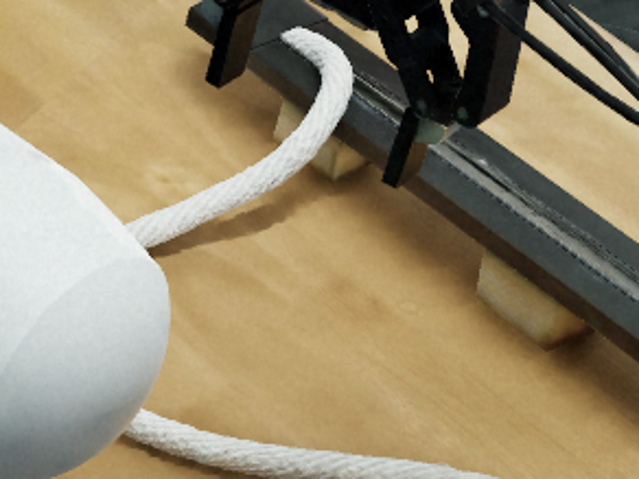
Can you tell how far the black grooved bar at pixel 567,281 is from the camera in centimeters? Tell me briefly.
189 centimetres.

How far from the camera would you say the spot at 55,381 is in centimeters? Tell me briefly.
The depth is 118 centimetres.

Let me know how far beyond the spot at 64,176 the spot at 110,101 sits along the viewing direction. (in centimeters) Tell me briefly.
Approximately 81 centimetres.

Any idea how far the black grooved bar at pixel 567,281 is from the white rope at pixel 436,473 in centimeters? Tell me briefly.
About 15 centimetres apart.

Camera-to-spot at 598,410 range in centimeters? Tell me briefly.
Estimated at 190 centimetres.

Q: distance between the spot at 598,410 and the spot at 55,381 in centimeters? Tell me briefly.
~76 centimetres

For this image, determine the depth of the white rope at pixel 436,473. (in centimeters) Tell me briefly.
Maybe 180 centimetres.

Find the distance between the spot at 384,149 and the camera. (in centimeters) Tell me briefly.
The camera is 196 centimetres from the spot at 384,149.

